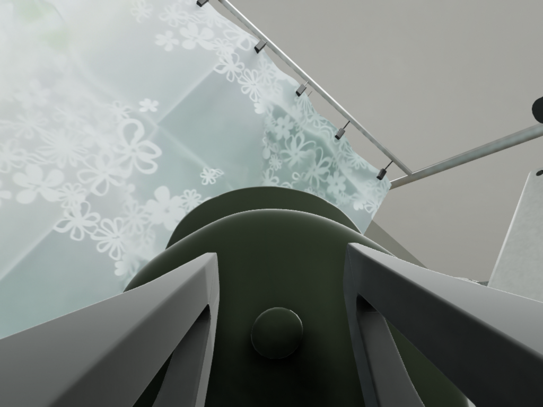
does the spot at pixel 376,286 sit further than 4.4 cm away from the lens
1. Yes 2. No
1
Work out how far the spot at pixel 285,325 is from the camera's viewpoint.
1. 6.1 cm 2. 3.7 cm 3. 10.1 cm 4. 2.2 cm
3
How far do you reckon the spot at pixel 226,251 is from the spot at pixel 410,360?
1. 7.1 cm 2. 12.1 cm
1
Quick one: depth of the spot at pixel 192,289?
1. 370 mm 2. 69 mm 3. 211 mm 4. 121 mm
2
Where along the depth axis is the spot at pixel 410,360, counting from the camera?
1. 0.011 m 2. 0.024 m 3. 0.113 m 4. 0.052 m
3
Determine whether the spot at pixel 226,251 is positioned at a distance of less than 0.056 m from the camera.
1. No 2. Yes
1
